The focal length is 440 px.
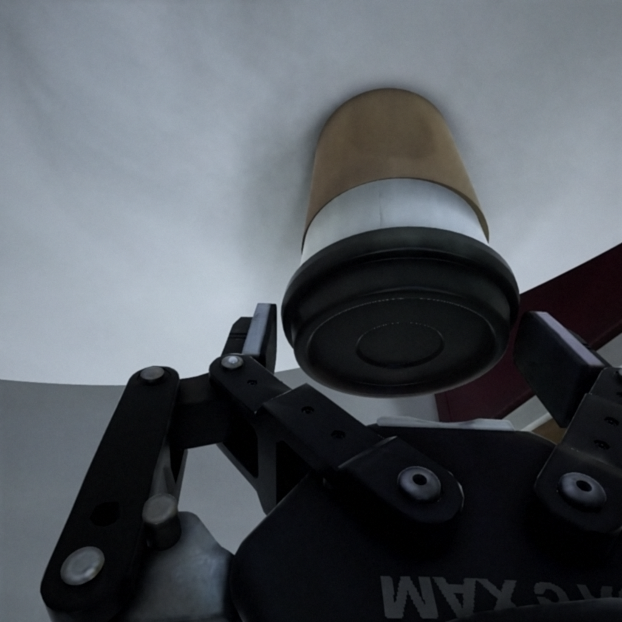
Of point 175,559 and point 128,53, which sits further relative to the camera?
point 128,53

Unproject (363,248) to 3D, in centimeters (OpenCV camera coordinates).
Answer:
(1.5, -1.8, 12.5)

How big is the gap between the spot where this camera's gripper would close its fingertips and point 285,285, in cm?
12.4

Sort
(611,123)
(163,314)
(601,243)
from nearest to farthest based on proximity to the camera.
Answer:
(611,123) < (601,243) < (163,314)

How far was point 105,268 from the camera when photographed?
0.896 ft

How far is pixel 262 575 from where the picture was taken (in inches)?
2.55

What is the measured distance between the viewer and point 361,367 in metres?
0.163

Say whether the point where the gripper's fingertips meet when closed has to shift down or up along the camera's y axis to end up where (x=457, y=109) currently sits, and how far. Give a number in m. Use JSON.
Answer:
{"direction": "up", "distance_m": 0.086}

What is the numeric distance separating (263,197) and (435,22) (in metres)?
0.106

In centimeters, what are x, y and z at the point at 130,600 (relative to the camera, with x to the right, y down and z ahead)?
(-2.7, 4.4, 6.6)

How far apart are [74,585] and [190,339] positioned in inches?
11.23

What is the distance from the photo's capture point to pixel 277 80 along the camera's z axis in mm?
176

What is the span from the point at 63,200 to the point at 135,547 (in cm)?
21.3

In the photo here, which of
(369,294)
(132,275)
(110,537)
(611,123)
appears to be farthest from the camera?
(132,275)

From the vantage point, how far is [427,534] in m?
0.065

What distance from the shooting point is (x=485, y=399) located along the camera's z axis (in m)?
0.567

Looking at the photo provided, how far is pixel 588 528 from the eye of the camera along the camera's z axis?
0.064 metres

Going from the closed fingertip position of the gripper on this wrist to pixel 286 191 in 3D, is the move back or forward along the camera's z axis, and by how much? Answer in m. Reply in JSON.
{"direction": "forward", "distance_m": 0.052}

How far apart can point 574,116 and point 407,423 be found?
166 millimetres

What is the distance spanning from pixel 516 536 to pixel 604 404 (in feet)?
0.132

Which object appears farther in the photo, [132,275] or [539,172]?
[132,275]

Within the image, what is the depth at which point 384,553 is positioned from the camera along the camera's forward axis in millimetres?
68

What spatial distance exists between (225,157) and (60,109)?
0.071m

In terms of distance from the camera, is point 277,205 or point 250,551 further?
point 277,205

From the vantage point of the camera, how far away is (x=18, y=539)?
53.4 cm

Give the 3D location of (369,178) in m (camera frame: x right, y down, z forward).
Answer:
(0.019, -0.044, 0.148)

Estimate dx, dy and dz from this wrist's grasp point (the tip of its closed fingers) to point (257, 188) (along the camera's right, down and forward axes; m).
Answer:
(-0.058, -0.063, 0.051)
